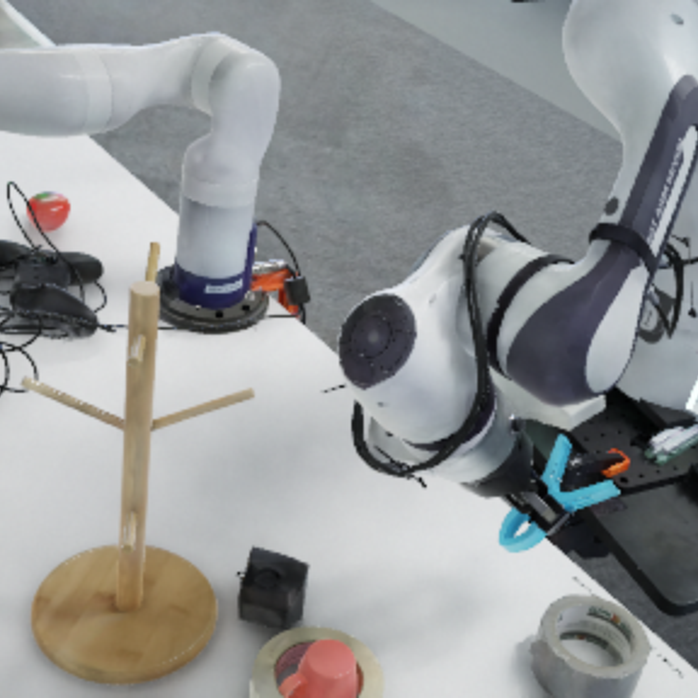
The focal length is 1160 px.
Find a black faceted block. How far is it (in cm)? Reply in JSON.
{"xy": [260, 587], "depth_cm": 104.8}
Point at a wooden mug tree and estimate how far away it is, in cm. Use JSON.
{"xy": [115, 614], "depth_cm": 103.8}
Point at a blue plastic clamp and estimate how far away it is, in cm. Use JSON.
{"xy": [561, 461], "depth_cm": 113.1}
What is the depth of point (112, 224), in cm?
165.4
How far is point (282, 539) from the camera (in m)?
1.175
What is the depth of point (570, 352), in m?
0.801
